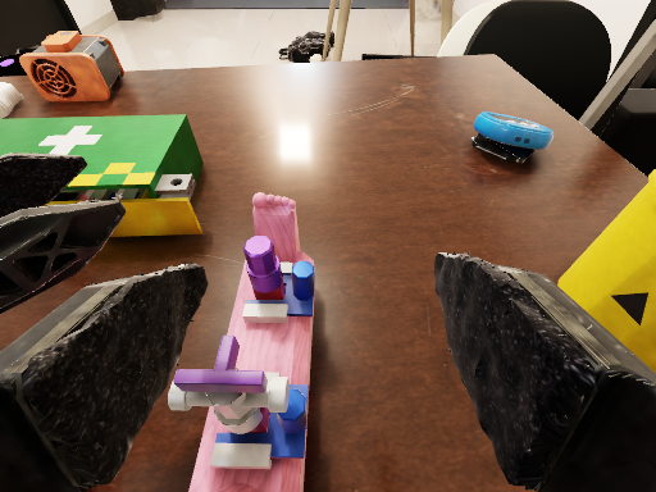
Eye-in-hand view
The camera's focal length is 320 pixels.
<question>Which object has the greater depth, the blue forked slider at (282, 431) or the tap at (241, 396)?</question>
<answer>the blue forked slider</answer>
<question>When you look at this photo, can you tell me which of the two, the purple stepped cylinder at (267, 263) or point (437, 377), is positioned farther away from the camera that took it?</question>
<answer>point (437, 377)</answer>
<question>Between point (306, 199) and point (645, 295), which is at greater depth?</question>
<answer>point (306, 199)</answer>
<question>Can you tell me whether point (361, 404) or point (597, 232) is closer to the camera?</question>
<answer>point (361, 404)</answer>
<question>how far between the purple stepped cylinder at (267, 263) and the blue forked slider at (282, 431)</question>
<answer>roughly 7.7 cm</answer>
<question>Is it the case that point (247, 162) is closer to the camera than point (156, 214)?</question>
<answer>no</answer>
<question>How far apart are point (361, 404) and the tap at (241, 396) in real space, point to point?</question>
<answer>roughly 10.1 cm</answer>
